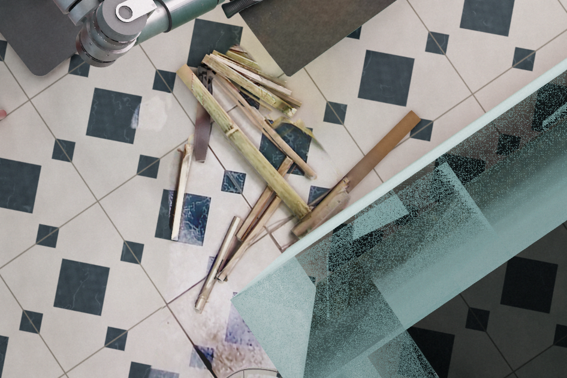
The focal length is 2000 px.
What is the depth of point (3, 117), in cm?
492.5
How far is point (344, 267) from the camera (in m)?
4.58
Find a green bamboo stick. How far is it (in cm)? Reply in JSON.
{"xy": [280, 189], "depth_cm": 486.1}
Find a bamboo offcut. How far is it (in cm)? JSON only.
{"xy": [363, 168], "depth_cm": 486.1}
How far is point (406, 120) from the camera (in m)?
4.86
